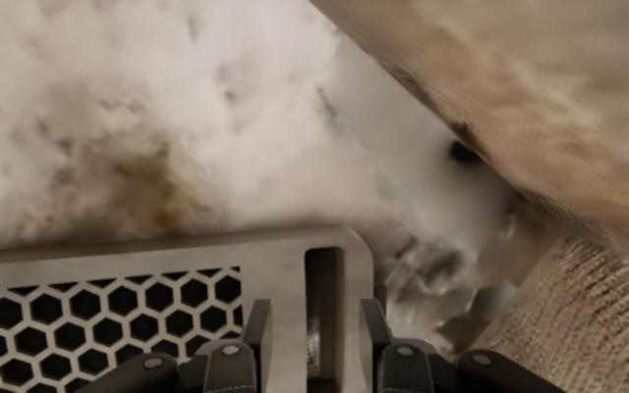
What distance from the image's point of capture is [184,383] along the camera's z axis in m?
0.10

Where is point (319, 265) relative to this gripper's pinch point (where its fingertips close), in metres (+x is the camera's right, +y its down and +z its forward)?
(0.002, -0.013, 0.052)

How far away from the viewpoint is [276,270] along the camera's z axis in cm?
18.1

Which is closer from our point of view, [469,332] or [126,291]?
[126,291]

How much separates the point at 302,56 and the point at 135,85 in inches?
2.92

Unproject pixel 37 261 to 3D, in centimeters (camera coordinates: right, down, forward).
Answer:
(-11.3, 2.7, 16.1)

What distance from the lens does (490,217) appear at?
0.22 meters

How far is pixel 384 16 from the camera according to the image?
147 mm

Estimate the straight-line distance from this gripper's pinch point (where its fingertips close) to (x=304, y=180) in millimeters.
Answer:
73

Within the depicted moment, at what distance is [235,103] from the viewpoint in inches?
7.04

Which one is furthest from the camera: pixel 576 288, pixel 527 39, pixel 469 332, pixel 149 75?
pixel 469 332

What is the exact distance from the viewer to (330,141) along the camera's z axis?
7.59 inches

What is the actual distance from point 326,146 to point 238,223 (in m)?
0.06

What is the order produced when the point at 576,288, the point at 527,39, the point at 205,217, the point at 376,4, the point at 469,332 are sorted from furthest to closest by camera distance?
the point at 469,332
the point at 576,288
the point at 205,217
the point at 376,4
the point at 527,39

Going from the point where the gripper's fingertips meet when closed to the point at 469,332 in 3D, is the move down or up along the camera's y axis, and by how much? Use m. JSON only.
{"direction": "down", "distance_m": 0.035}

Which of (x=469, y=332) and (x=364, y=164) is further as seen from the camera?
(x=469, y=332)

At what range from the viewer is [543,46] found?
0.11 meters

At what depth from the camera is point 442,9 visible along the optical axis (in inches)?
4.84

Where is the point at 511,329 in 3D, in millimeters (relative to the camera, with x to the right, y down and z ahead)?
(116, 78, 231)

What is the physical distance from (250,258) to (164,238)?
43 mm

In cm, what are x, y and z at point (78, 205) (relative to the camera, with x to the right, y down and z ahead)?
(-10.5, 0.4, 17.5)

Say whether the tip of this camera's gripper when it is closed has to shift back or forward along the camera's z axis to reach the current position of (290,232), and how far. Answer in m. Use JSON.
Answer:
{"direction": "forward", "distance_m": 0.042}

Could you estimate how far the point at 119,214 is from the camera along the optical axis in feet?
0.59

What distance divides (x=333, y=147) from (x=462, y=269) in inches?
4.21

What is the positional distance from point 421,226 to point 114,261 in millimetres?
152

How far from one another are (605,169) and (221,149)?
15.6 cm
